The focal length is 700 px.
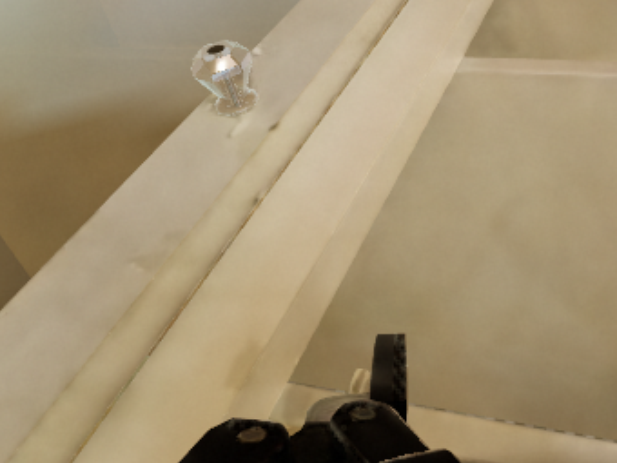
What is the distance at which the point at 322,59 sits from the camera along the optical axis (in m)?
0.404

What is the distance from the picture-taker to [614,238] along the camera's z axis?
49.4cm

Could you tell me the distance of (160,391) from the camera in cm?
27.1

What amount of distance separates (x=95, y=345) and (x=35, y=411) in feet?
0.096

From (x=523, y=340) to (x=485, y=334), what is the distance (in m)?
0.036

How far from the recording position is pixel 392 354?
0.148m

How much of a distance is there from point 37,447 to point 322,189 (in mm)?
167

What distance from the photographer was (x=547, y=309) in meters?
0.571

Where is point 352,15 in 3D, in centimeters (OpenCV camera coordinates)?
(3.0, -13.3, 44.2)

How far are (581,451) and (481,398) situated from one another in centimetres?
47.4

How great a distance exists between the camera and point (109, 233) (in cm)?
32.2

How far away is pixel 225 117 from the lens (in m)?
0.379

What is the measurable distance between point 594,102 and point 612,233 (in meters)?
0.111

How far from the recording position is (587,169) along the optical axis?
468 millimetres

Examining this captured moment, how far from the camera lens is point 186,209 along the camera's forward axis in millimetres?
320

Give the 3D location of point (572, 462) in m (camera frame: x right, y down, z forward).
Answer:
(0.094, 0.082, 0.232)

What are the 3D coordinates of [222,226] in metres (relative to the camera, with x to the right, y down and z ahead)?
(-0.037, -0.002, 0.325)
